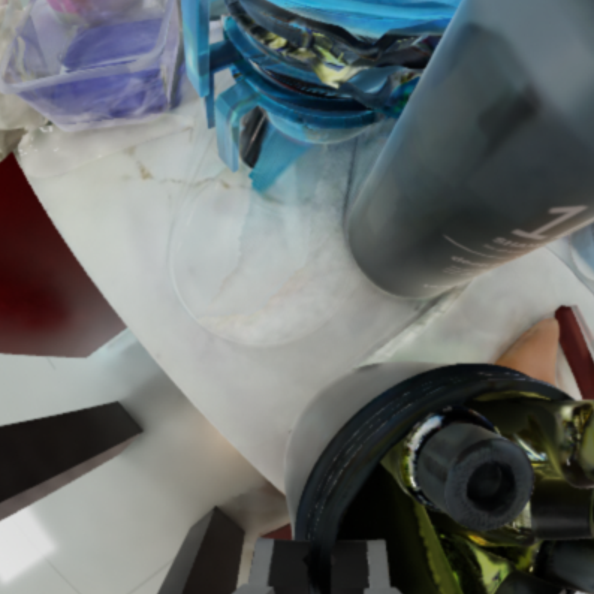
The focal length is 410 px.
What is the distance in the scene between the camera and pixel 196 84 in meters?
0.173

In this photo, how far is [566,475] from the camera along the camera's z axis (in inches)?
3.55

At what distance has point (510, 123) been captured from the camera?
0.080 m

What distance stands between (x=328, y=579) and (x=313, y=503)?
0.078ft

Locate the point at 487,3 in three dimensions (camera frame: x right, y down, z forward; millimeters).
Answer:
(43, -69, 70)

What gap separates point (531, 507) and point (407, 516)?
4.5 centimetres

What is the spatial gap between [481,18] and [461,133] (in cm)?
3.3

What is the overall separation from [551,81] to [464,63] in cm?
2.6

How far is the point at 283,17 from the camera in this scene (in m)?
0.127

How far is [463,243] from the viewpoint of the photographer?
0.456 ft

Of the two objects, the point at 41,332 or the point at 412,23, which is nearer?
the point at 412,23

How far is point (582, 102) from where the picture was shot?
6.2 cm

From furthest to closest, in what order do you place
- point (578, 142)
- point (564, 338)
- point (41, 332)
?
point (41, 332) > point (564, 338) > point (578, 142)

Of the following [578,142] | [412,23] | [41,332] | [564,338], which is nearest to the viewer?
[578,142]

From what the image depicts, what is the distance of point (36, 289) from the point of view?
27.34 inches

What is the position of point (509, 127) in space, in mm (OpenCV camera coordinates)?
(50, -39, 81)

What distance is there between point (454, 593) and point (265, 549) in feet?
0.203

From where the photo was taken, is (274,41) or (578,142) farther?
(274,41)

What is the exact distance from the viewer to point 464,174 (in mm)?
107

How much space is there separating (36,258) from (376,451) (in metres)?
0.703

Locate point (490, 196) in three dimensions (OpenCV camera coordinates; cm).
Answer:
(5.5, -2.8, 10.6)

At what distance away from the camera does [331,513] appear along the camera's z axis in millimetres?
97

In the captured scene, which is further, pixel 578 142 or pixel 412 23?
pixel 412 23
